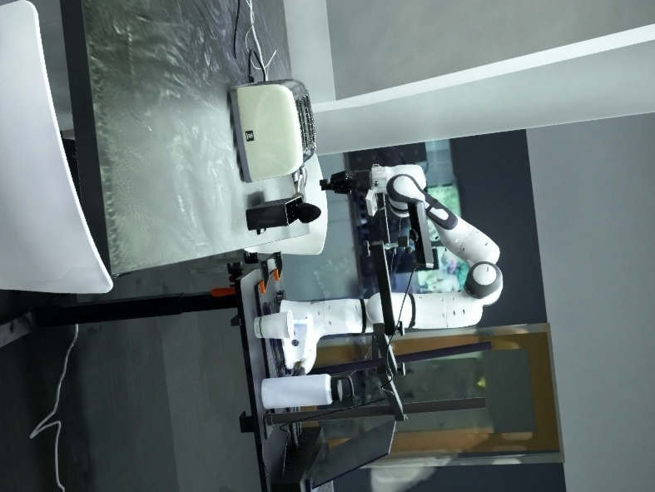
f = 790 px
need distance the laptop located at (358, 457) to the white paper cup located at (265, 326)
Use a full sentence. distance from the laptop located at (358, 457) to the white paper cup located at (265, 326) is roughly 53 centimeters
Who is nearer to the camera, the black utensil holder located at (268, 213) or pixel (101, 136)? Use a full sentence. Between the black utensil holder located at (268, 213) and pixel (101, 136), the one more in the foreground is pixel (101, 136).
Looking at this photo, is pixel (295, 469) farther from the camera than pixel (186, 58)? yes
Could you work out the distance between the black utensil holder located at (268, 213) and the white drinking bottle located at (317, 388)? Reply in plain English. Straight-line distance, the black utensil holder located at (268, 213) to the white drinking bottle located at (317, 388): 60 centimeters.
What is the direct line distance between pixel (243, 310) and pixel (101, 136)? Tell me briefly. Pixel (243, 310) and pixel (101, 136) sit about 112 centimeters from each other.
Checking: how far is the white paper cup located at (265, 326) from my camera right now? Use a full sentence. The z-distance from the camera to the white paper cup located at (265, 326) is 242 centimeters.
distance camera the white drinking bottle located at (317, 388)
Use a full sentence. The white drinking bottle located at (317, 388) has a depth from the camera of 240 centimeters.
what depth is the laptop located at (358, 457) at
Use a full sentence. The range from the camera to the laptop located at (358, 457) is 255 centimeters.
